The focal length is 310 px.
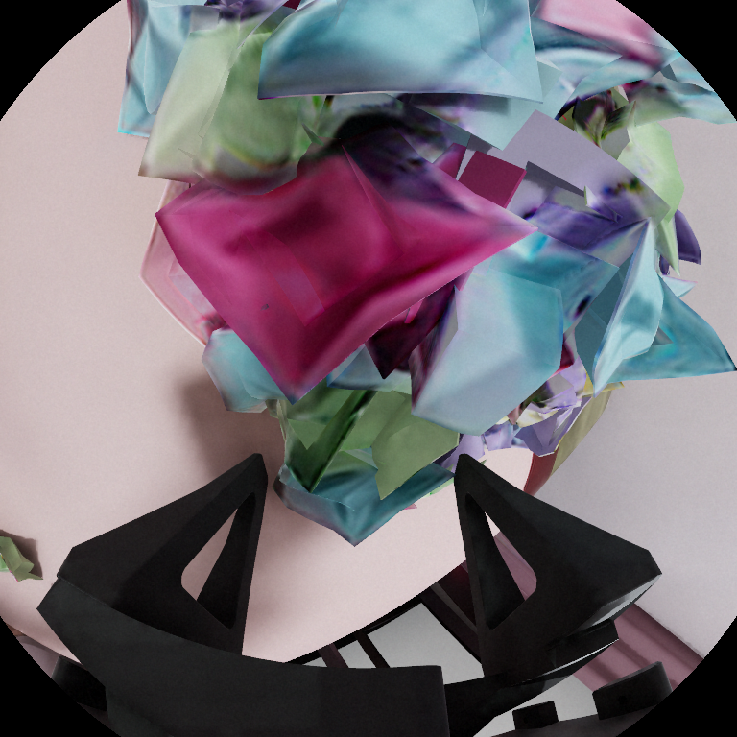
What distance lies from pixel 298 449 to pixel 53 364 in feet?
0.318

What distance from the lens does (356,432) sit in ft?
0.313

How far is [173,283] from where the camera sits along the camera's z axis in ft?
0.228

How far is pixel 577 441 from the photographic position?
38.3 centimetres

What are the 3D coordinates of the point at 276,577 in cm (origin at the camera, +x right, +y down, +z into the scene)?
(-6.0, 13.7, 16.2)

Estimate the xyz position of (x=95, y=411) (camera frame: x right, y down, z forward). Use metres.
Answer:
(-0.102, 0.016, 0.081)

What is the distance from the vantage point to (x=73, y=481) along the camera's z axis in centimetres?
8.1

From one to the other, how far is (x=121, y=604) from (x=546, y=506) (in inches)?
3.59

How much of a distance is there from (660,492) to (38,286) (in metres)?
0.753

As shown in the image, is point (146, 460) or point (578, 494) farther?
point (578, 494)

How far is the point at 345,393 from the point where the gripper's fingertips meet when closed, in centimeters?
2.8

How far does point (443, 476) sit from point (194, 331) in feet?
0.323

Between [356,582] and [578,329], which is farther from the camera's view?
[356,582]

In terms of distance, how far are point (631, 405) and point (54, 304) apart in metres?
0.635

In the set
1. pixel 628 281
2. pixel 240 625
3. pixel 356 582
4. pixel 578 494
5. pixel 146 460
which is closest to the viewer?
pixel 628 281

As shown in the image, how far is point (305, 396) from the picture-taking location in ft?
0.344

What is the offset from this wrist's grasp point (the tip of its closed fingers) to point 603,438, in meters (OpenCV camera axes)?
(0.451, 0.096, 0.347)

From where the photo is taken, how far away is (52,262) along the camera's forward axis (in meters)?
0.057

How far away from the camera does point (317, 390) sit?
106 millimetres

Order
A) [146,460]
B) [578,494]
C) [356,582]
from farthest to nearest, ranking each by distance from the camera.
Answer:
[578,494], [356,582], [146,460]

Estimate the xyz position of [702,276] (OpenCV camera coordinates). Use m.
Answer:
(0.414, -0.114, 0.201)

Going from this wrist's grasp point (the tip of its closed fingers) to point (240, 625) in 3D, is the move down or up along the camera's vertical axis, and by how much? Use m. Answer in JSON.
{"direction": "down", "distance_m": 0.045}

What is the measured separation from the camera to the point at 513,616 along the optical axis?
5.2cm

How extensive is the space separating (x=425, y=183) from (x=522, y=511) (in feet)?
0.236

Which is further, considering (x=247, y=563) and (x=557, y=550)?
(x=247, y=563)

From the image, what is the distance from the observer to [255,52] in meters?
0.034

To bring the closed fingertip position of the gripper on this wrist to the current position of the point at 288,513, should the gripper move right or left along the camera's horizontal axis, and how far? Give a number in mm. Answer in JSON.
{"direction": "left", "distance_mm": 39}
